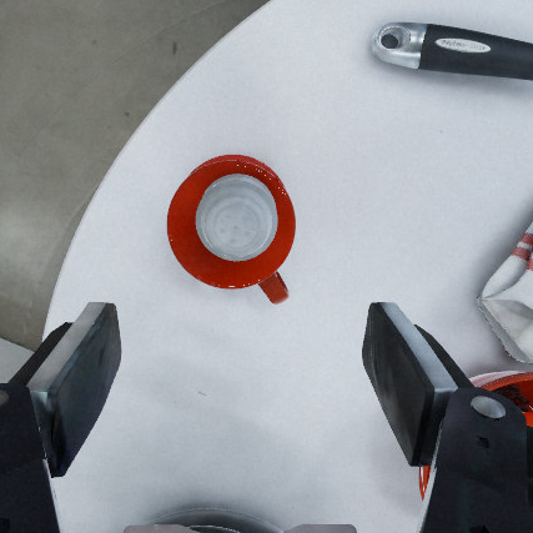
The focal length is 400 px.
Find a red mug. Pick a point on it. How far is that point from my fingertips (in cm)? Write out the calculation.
Where the fingertips would meet: at (241, 315), depth ≈ 12.3 cm
Red mug: at (239, 270), depth ≈ 24.4 cm
Forward = object depth - fingertip depth = 24.4 - 12.3 = 12.1 cm
Right of the fingertips ≈ -0.2 cm
Down from the fingertips ≈ -0.8 cm
Total distance = sqrt(forward^2 + right^2 + down^2) = sqrt(12.1^2 + (-0.2)^2 + (-0.8)^2) = 12.1 cm
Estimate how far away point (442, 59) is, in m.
0.278
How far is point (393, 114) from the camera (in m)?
0.307
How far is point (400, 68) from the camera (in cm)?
30.0
